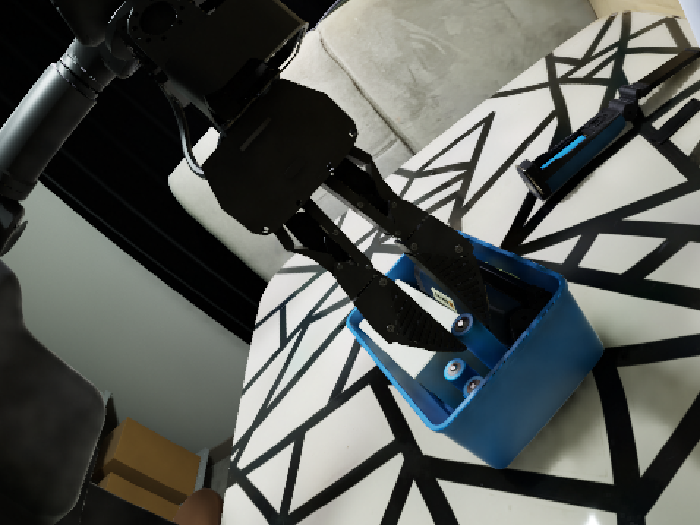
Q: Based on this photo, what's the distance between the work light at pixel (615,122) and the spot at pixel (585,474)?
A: 0.365 metres
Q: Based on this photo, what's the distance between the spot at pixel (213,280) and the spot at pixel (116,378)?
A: 0.768 metres
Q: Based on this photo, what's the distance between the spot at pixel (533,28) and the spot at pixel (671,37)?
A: 0.340 metres
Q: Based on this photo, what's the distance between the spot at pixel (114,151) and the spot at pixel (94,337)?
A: 0.820 metres
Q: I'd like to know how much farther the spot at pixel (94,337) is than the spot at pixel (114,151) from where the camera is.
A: 0.429 metres
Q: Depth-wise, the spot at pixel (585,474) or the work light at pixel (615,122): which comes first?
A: the spot at pixel (585,474)
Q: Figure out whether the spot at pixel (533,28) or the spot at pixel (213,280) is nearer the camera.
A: the spot at pixel (533,28)
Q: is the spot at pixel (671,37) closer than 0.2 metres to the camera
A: no
